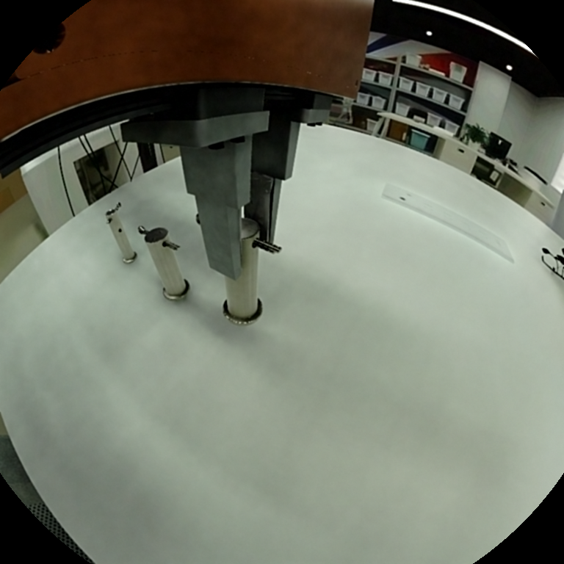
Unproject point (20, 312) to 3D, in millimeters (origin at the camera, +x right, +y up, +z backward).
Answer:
(-326, -38, -159)

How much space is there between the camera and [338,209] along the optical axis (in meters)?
0.318

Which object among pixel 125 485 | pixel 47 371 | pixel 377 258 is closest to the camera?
pixel 125 485

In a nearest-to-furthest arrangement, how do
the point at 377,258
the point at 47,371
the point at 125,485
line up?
1. the point at 125,485
2. the point at 47,371
3. the point at 377,258

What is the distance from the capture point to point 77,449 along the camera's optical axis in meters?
0.094

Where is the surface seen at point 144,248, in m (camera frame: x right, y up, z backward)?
(-0.162, 0.039, -0.241)

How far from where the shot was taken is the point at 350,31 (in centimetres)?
5.6

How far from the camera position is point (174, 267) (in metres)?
0.176

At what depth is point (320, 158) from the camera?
475mm

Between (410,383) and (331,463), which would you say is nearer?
(331,463)

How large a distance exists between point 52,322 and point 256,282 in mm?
235

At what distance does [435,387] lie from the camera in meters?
0.151

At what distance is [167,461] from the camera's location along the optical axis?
108 mm

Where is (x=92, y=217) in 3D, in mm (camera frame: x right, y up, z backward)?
(-315, 107, -290)

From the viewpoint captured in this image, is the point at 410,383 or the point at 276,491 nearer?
the point at 276,491

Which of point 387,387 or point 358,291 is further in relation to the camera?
point 358,291

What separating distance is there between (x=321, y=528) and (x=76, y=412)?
19.5cm

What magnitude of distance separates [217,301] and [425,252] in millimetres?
261

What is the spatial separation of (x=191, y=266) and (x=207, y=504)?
0.207 m

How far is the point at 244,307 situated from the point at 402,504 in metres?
0.175

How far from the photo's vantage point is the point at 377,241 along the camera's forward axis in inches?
10.73

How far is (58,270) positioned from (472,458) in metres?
0.485

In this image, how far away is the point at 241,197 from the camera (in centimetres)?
7.3
